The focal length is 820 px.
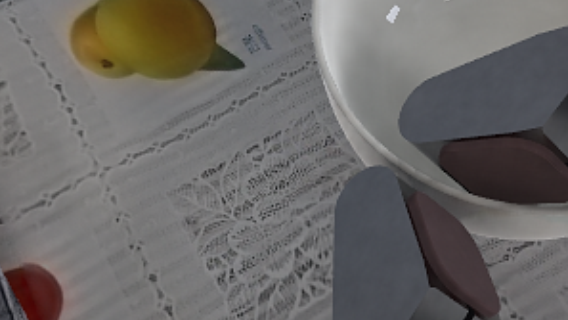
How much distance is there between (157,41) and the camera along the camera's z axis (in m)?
0.419

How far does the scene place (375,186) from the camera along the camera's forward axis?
21.1 centimetres

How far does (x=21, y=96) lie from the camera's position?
0.411 m

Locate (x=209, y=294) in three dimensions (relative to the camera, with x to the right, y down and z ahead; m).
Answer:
(-0.032, 0.057, 0.360)

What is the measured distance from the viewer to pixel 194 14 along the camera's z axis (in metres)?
0.425

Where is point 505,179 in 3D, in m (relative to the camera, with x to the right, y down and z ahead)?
(0.056, 0.005, 0.204)

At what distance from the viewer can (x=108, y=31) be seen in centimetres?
42.4

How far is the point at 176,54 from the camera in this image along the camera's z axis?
0.415 metres

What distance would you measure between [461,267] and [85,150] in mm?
242

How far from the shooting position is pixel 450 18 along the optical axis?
295mm

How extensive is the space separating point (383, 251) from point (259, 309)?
0.167 meters

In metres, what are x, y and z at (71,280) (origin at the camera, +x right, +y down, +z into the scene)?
(-0.092, 0.052, 0.367)

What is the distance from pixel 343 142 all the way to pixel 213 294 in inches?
3.61

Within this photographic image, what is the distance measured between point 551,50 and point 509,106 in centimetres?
1.7

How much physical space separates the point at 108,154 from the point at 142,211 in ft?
0.115

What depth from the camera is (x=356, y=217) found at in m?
0.210

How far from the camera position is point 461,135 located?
0.198 m
